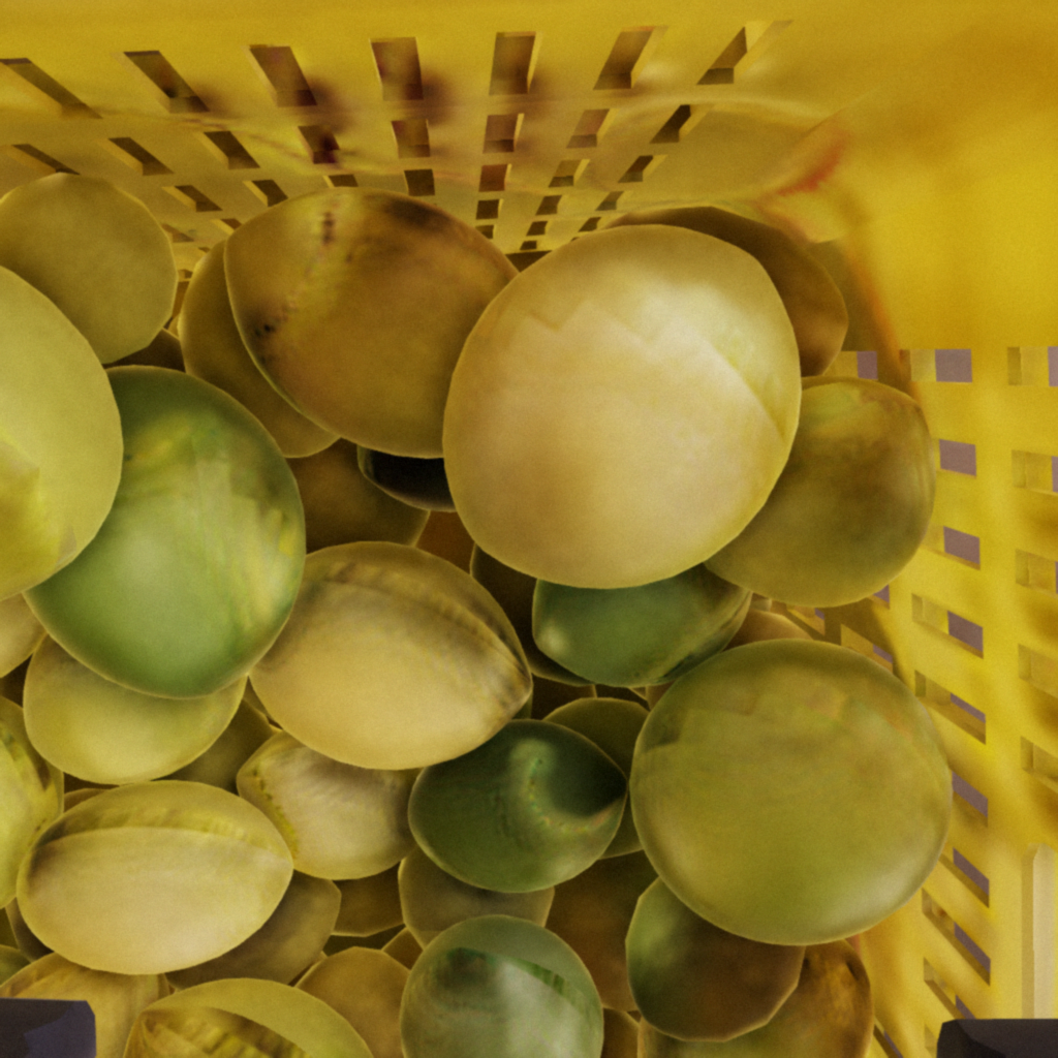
Estimate the camera's range to the pale yellow lemon near (x=227, y=872).
A. 0.745 metres
B. 0.115 metres
C. 0.214 metres
D. 0.399 metres
C.
The round pale yellow lemon near (x=668, y=414) — how wide is it in reality?
A. 0.104 metres
B. 0.052 metres
C. 0.147 metres
D. 0.074 metres
B.
How wide is the pale yellow lemon near (x=227, y=872), so I know how far to open the claw?
A. 0.055 metres
B. 0.037 metres
A.
